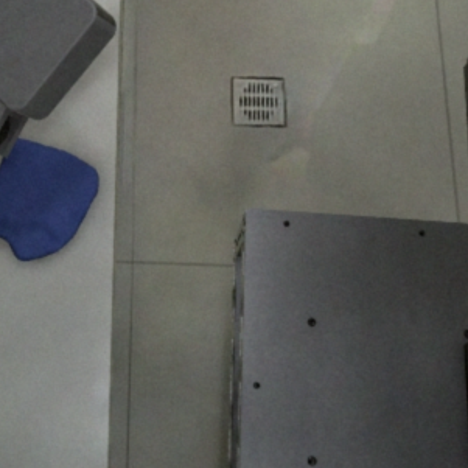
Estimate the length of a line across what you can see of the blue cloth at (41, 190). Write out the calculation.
True size ≈ 11.2 cm
Endpoints: (10, 249), (63, 150)
Size in pixels = √((63 - 10)² + (249 - 150)²) = 112 px
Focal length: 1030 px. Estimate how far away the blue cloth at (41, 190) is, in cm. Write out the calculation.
Depth = focal length · true size / size in pixels = 1030 · 11.2 / 112 = 103.0 cm
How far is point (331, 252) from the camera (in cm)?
150.1
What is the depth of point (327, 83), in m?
2.045
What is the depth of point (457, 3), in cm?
210.5
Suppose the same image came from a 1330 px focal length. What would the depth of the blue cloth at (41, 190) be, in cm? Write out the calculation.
Depth = focal length · true size / size in pixels = 1330 · 11.2 / 112 = 133.0 cm
